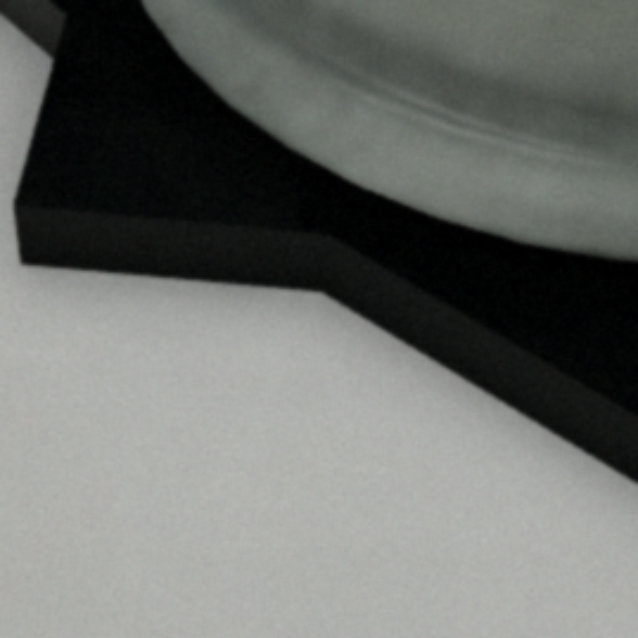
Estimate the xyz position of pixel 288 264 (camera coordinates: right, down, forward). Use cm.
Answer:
(-0.3, -0.6, 13.7)

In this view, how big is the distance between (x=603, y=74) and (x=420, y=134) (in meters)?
0.019

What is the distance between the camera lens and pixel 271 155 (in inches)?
5.55

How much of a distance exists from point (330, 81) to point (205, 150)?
0.81 inches

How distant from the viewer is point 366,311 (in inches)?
5.42

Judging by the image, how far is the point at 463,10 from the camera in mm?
108

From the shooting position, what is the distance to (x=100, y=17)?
0.505 feet

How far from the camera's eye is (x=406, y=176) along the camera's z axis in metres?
0.127

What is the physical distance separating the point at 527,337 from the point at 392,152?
0.071ft

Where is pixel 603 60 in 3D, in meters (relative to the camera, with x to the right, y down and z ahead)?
(0.023, -0.021, 0.109)

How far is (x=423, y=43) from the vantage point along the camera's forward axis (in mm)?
118

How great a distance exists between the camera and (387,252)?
5.24 inches

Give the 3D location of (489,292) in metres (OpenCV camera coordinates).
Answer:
(0.017, -0.003, 0.131)

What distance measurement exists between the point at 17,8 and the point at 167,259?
0.146 ft

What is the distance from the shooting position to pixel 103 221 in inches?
5.28

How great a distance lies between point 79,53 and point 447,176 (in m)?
0.048

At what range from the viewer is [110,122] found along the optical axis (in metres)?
0.142

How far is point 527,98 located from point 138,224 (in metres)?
0.041
